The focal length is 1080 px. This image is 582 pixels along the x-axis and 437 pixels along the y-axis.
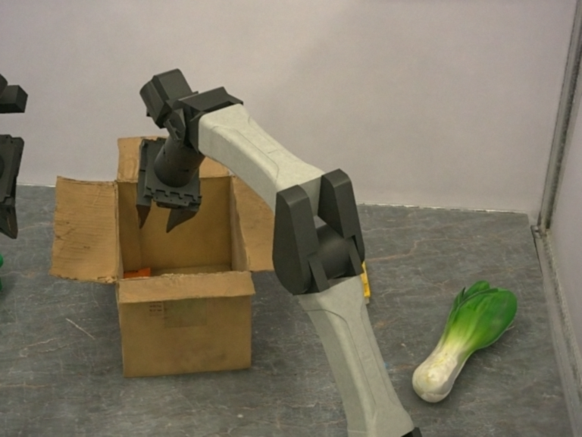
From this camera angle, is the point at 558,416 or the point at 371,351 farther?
the point at 558,416

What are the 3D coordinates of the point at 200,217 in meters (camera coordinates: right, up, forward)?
(-0.145, 0.002, 1.732)

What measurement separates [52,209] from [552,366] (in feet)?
2.956

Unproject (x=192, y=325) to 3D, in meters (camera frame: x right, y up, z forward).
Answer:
(-0.139, -0.151, 1.525)

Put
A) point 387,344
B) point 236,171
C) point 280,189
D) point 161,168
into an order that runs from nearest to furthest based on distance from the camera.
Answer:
point 280,189 < point 236,171 < point 161,168 < point 387,344

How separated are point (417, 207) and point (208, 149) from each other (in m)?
0.735

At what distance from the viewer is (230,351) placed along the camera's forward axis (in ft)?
5.126

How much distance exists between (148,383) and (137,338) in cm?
7.9

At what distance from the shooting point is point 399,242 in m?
1.862

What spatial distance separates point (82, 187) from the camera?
1.636 m

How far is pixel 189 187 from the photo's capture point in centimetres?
150.2

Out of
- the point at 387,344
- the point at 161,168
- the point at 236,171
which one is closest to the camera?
the point at 236,171

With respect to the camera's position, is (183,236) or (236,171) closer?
(236,171)

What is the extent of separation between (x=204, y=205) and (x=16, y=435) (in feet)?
1.535

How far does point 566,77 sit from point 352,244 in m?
0.721

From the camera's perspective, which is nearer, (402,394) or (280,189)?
(280,189)

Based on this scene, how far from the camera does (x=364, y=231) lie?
188.8 cm

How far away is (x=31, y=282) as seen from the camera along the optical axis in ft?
5.729

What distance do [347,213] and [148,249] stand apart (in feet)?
1.957

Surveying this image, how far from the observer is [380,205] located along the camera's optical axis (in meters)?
1.954

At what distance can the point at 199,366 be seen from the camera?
157.0 cm

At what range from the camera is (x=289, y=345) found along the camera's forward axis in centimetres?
163.5

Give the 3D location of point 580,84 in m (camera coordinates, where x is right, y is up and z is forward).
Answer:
(0.481, 0.223, 1.801)
